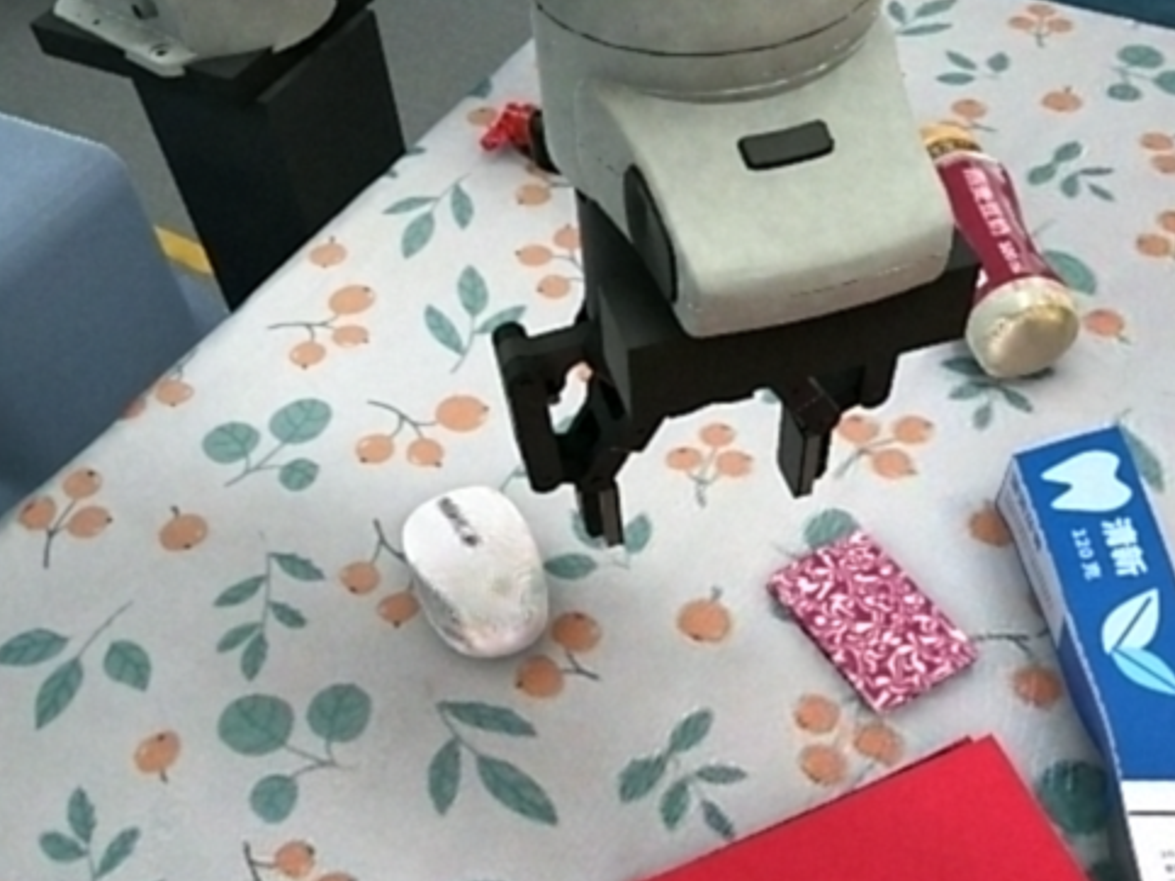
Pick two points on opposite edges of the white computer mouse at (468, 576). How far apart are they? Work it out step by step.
Real size ~ 5.9 cm
Opposite edges: (418, 593), (537, 554)
Size in the image = sqrt((537 - 418)**2 + (593 - 554)**2) = 125 px
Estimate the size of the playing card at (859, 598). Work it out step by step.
Real size ~ 8.6 cm
Opposite edges: (820, 550), (930, 686)
Size in the image = sqrt((930 - 820)**2 + (686 - 550)**2) = 175 px
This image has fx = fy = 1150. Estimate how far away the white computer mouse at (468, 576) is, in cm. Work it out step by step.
Depth = focal length * real size / size in the image = 1150 * 5.9 / 125 = 54.3 cm
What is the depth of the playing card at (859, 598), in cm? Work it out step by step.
Depth = focal length * real size / size in the image = 1150 * 8.6 / 175 = 56.5 cm
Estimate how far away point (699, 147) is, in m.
0.259
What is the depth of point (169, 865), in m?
0.491
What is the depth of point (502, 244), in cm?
72.2
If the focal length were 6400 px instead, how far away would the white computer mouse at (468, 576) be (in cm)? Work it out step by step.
Depth = focal length * real size / size in the image = 6400 * 5.9 / 125 = 302.1 cm
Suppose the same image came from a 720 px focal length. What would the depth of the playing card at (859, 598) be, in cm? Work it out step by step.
Depth = focal length * real size / size in the image = 720 * 8.6 / 175 = 35.4 cm
